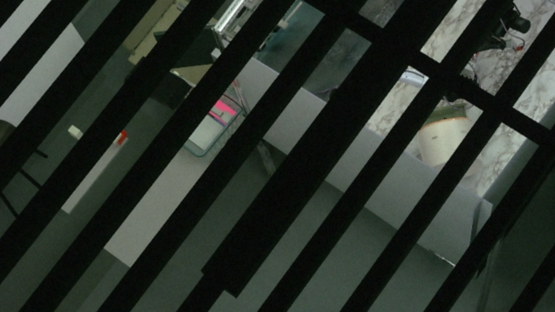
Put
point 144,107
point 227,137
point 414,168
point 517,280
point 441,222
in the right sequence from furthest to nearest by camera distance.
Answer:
point 144,107 > point 517,280 > point 227,137 > point 441,222 > point 414,168

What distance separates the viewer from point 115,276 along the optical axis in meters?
5.501

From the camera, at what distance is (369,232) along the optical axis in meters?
5.424

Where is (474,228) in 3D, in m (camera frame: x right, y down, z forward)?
(0.669, 0.246, 3.910)

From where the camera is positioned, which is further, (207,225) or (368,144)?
(207,225)

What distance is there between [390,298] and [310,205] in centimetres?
58.8

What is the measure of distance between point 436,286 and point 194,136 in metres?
1.371

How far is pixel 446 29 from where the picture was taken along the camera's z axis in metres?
4.873

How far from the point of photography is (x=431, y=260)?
5.345m

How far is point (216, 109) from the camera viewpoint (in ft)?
15.060

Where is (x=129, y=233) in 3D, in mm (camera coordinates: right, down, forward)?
(-610, 320, 4741)

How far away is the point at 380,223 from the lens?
5.433 metres

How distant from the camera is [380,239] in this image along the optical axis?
540.6 cm

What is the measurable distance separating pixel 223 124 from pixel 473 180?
1058 millimetres

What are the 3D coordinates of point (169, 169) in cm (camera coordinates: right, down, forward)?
(-45.1, 5.8, 481.2)

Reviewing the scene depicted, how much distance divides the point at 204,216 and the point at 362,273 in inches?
31.97

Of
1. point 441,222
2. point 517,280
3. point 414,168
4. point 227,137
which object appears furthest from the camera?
point 517,280

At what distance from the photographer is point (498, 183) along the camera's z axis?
3763mm

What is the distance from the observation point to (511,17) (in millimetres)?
4514

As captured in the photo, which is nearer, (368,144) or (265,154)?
(368,144)

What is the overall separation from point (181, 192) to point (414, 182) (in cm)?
119.3

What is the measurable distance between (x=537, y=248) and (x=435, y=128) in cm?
114.8

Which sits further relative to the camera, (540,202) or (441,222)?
(540,202)
